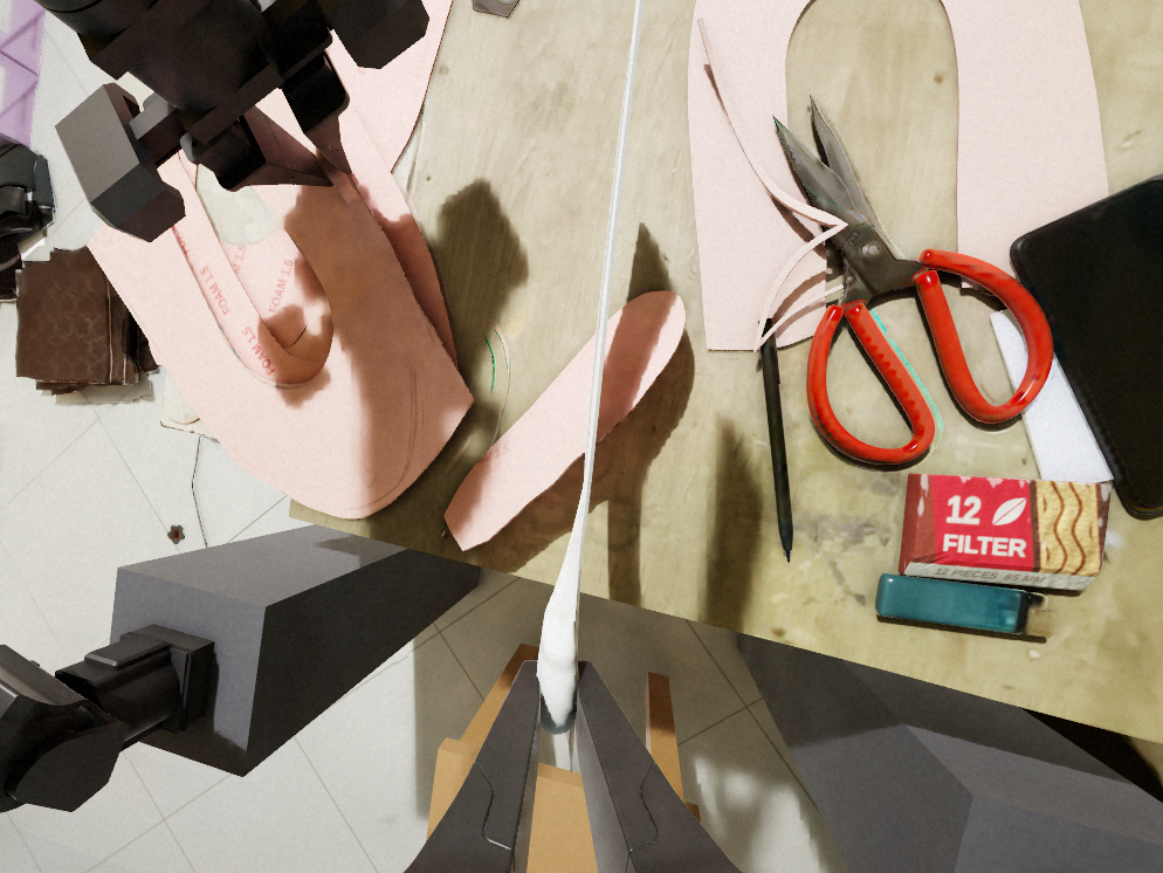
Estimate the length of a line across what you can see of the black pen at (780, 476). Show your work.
Actual size ~ 13.3 cm
Opposite edges: (767, 338), (789, 561)
Apparent size = sqrt((789 - 767)**2 + (561 - 338)**2) = 224 px
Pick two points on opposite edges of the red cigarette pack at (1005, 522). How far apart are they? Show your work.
Actual size ~ 6.0 cm
Opposite edges: (1000, 583), (1009, 477)
Apparent size = sqrt((1009 - 1000)**2 + (583 - 477)**2) = 106 px
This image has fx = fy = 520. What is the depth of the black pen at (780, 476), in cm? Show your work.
Depth = focal length * actual size / apparent size = 520 * 13.3 / 224 = 30.9 cm
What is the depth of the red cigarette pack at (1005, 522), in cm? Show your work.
Depth = focal length * actual size / apparent size = 520 * 6.0 / 106 = 29.4 cm
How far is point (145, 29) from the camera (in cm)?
18.9
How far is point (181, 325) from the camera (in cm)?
38.9
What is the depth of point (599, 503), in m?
0.338
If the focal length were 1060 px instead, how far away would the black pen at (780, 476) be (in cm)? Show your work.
Depth = focal length * actual size / apparent size = 1060 * 13.3 / 224 = 62.9 cm
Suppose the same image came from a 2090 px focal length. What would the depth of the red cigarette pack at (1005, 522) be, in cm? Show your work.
Depth = focal length * actual size / apparent size = 2090 * 6.0 / 106 = 118.3 cm
